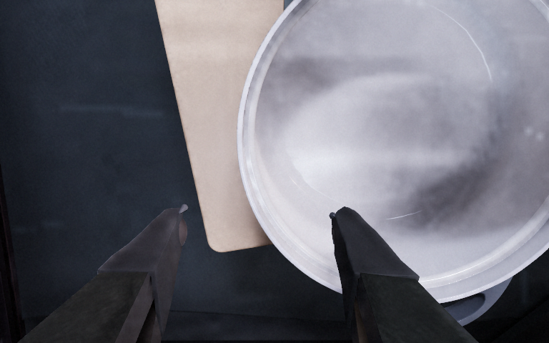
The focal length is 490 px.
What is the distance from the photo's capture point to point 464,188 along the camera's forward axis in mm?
208

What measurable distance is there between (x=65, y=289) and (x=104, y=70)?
6.19 inches

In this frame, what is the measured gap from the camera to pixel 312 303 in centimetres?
35.1

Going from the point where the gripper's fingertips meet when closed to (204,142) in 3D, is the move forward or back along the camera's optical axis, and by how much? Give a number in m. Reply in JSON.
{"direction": "forward", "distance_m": 0.072}

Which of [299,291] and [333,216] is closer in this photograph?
[333,216]

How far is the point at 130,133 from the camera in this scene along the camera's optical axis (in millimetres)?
315

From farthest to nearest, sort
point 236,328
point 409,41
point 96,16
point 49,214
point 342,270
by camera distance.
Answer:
point 236,328, point 49,214, point 96,16, point 409,41, point 342,270

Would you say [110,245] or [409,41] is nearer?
[409,41]

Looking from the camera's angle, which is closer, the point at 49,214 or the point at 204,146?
the point at 204,146

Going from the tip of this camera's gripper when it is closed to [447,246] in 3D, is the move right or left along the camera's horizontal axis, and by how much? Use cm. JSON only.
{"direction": "right", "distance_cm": 7.1}

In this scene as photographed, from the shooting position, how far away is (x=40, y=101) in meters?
0.308

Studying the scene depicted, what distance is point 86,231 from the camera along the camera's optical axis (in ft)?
1.092

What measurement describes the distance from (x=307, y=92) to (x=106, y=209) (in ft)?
0.630

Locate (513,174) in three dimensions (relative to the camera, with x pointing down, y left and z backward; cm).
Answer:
(0.1, -9.2, -18.7)

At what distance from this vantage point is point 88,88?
0.307 meters

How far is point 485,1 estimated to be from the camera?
173 mm

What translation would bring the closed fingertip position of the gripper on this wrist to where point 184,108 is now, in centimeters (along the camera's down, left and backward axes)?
(-3.8, 3.3, -6.8)

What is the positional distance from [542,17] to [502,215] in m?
0.070

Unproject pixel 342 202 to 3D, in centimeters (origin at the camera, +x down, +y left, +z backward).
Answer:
(1.4, -2.9, -21.1)

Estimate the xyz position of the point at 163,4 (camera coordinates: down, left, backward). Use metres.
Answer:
(-0.066, 0.044, -0.191)

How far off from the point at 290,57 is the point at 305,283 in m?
0.199

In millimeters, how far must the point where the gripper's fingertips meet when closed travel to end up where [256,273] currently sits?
218

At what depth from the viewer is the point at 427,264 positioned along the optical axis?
0.179 metres

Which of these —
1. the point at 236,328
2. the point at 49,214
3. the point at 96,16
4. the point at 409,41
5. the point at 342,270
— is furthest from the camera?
the point at 236,328

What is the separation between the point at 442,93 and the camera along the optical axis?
0.653ft

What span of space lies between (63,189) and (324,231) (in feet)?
0.675

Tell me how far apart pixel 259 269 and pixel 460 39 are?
0.211m
